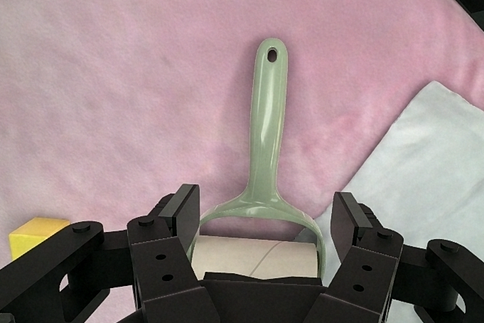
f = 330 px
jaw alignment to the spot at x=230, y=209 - 1.1 inches to the left, 1.6 inches down
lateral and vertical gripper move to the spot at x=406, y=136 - 4.3 inches to the right, 0.4 inches up
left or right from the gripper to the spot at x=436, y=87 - right
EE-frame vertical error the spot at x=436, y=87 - 1.8 inches up
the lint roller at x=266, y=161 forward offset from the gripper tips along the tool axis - 3.4 inches
